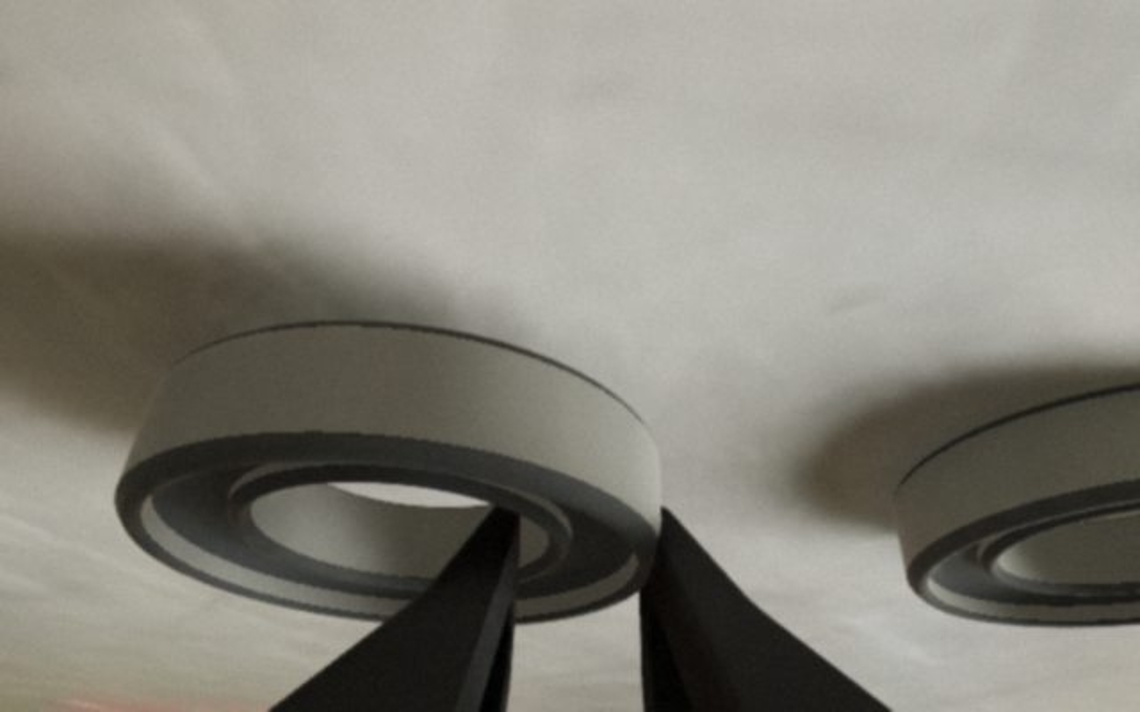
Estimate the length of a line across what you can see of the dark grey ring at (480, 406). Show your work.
Real size ≈ 6.3 cm
Edge pixels: (133, 440), (660, 506)
Apparent size = √((660 − 133)² + (506 − 440)²) = 531 px
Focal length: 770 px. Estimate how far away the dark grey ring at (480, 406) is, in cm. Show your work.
Distance = focal length × real size ÷ apparent size = 770 × 6.3 ÷ 531 = 9.1 cm
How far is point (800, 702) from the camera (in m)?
0.064
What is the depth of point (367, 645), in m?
0.070
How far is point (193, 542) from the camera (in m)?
0.116
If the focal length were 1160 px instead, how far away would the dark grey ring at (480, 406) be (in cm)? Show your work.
Distance = focal length × real size ÷ apparent size = 1160 × 6.3 ÷ 531 = 13.8 cm
